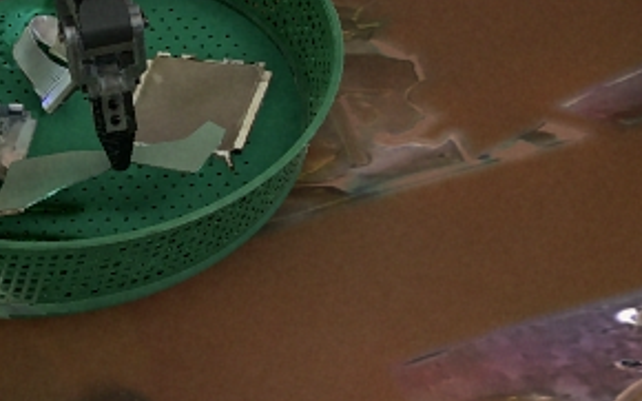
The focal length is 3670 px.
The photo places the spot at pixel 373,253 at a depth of 1.80 meters.
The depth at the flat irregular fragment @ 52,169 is 1.82 meters.
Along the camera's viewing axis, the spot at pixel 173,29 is 1.94 meters out.
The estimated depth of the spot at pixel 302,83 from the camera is 1.89 meters.
